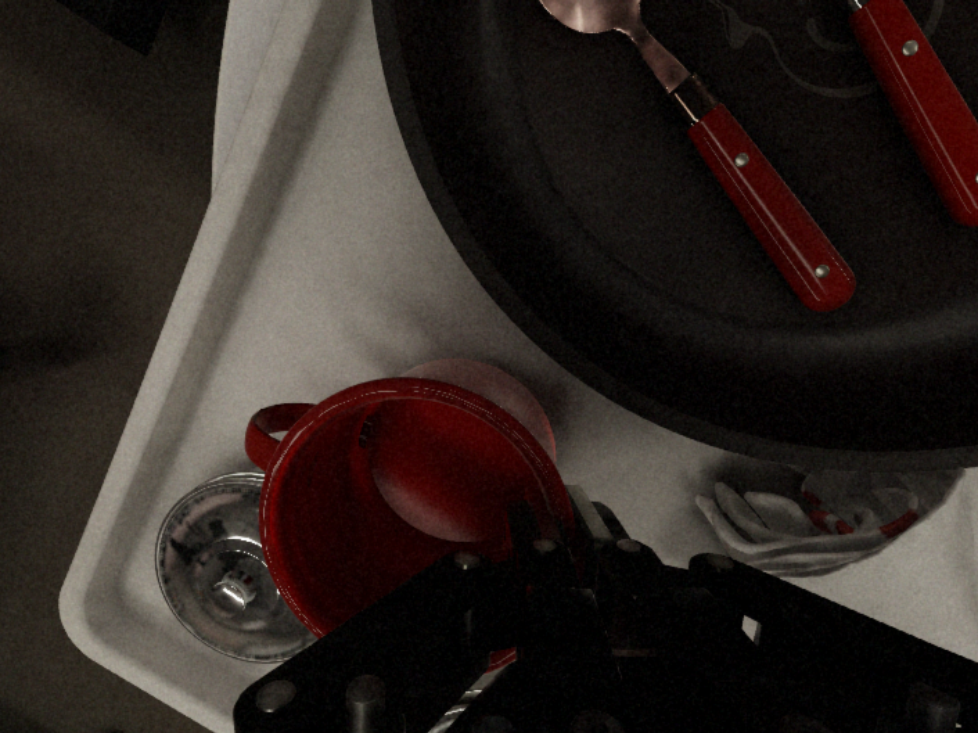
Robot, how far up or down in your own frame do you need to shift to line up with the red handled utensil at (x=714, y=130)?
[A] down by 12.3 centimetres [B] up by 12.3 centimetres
B
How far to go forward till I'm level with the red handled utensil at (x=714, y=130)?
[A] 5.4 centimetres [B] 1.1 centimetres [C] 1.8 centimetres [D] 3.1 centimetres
A
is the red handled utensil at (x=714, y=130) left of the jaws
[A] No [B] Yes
A
